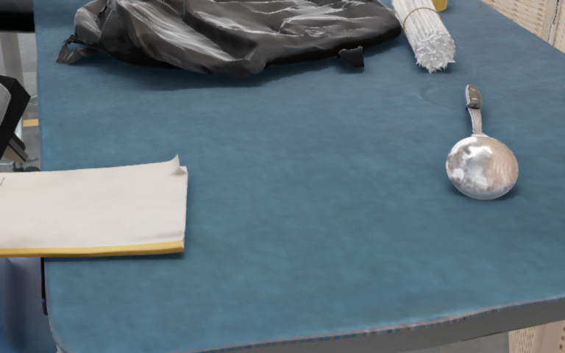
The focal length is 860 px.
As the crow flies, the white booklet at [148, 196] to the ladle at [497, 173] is 33.7cm.
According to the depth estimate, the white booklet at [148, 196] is 81.7cm from the camera.
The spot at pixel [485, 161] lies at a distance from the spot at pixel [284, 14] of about 50.7cm.
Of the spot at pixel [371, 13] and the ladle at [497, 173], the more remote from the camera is the spot at pixel [371, 13].
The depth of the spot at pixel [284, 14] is 125.2cm.
